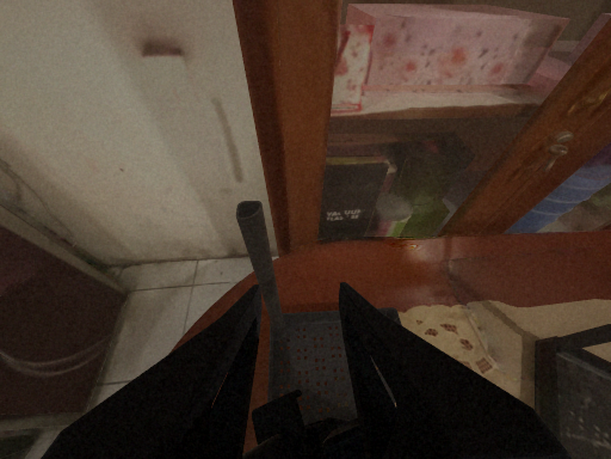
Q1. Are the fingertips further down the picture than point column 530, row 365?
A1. No.

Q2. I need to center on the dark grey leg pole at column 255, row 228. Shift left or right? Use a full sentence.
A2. To reach the dark grey leg pole at column 255, row 228, the hand has to go left.

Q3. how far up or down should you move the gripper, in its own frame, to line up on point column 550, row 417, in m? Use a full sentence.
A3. The up/down move of the end effector in its own frame that lines it up with point column 550, row 417 is 0.236 meters down.

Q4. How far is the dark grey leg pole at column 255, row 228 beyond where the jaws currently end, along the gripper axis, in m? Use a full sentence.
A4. The forward offset of the dark grey leg pole at column 255, row 228 from the gripper's fingertips along the tool axis is 0.030 meters.

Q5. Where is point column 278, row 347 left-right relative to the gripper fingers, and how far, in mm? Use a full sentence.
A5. Compared with the fingertips, point column 278, row 347 sits off to the side by 28 millimeters left.

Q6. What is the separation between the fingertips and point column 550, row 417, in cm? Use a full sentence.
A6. The straight-line distance between the gripper tips and point column 550, row 417 is 37.5 centimeters.

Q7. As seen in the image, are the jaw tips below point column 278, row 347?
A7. No.

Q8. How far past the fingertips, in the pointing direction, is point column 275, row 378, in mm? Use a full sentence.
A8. Along where the gripper points, the separation between its tips and point column 275, row 378 is 75 millimeters.

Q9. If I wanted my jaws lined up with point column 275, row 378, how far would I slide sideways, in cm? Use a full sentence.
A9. The side-to-side move that centers the gripper on point column 275, row 378 is 3.1 centimeters left.

